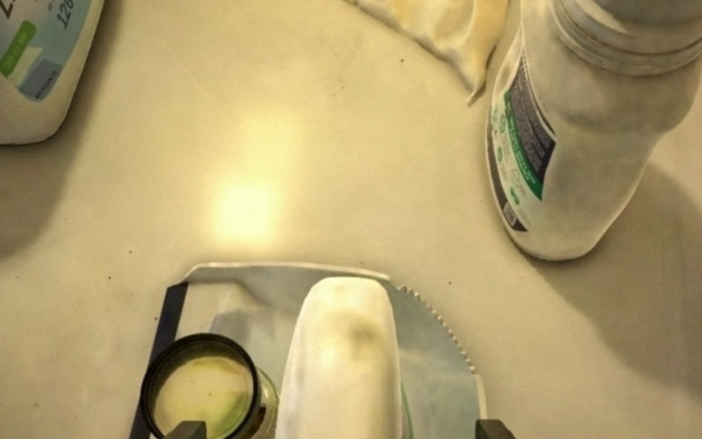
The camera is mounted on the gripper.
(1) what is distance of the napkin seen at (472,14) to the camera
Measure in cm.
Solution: 49.5 cm
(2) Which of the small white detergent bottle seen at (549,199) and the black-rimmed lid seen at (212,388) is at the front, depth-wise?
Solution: the black-rimmed lid
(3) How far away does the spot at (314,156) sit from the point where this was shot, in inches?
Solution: 18.7 in
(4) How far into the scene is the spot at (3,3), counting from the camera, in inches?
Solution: 16.1 in
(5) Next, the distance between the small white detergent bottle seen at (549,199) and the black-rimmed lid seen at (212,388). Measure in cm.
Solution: 20.6 cm
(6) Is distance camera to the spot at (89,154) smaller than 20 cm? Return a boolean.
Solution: false
